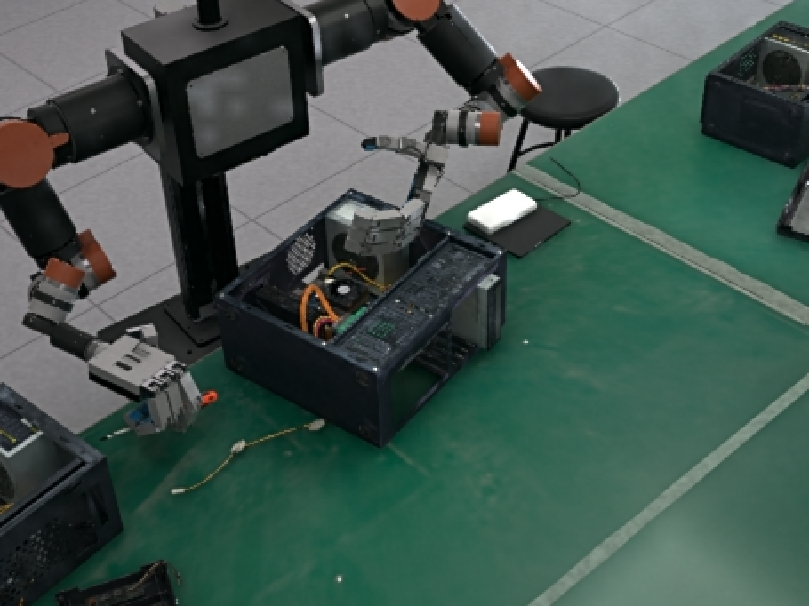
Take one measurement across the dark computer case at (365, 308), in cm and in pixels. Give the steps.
True span ≈ 43.6 cm
Edge pixels: (264, 255), (467, 362)
Apparent span = sqrt((467 - 264)^2 + (362 - 255)^2) = 229 px
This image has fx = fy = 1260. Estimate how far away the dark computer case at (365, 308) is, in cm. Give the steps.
Distance from the camera = focal length * true span / apparent span = 1260 * 43.6 / 229 = 239.9 cm
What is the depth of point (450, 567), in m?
2.01
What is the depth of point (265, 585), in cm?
200.1
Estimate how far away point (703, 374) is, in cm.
233.0
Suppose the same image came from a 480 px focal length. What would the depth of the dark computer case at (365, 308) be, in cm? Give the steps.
Distance from the camera = focal length * true span / apparent span = 480 * 43.6 / 229 = 91.4 cm
